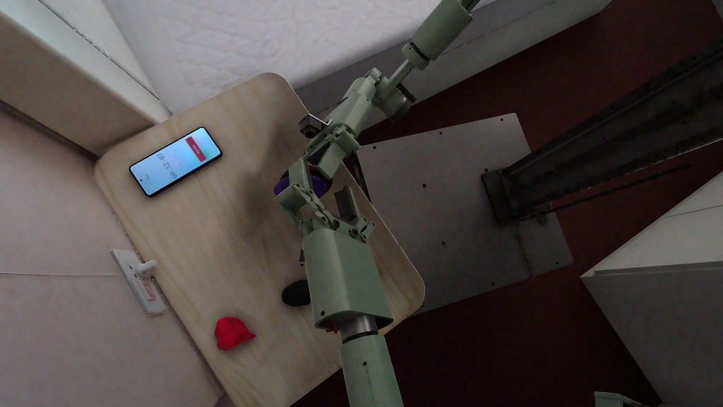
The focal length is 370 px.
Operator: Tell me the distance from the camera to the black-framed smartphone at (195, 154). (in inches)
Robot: 29.0 inches
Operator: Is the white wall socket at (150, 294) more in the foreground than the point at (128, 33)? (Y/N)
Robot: Y
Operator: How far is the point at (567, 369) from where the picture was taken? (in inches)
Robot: 57.4 inches
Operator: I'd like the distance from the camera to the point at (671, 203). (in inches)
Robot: 67.5 inches
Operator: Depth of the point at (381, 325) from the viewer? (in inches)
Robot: 15.9 inches
